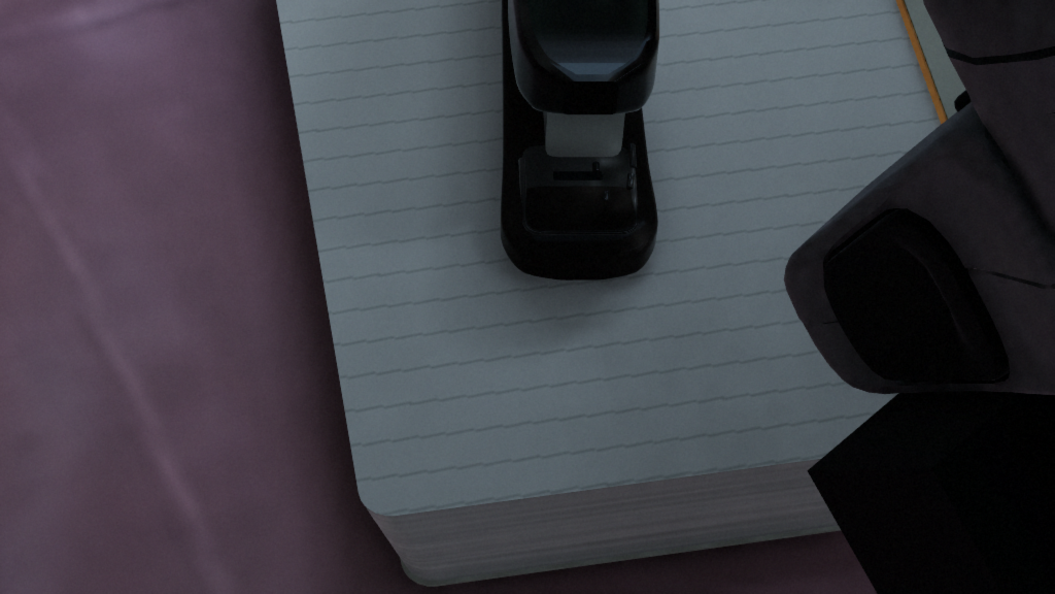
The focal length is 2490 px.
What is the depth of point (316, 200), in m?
0.506
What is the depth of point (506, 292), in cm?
49.3
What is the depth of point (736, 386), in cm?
48.1
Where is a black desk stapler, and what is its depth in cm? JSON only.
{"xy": [557, 198], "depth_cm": 49.7}
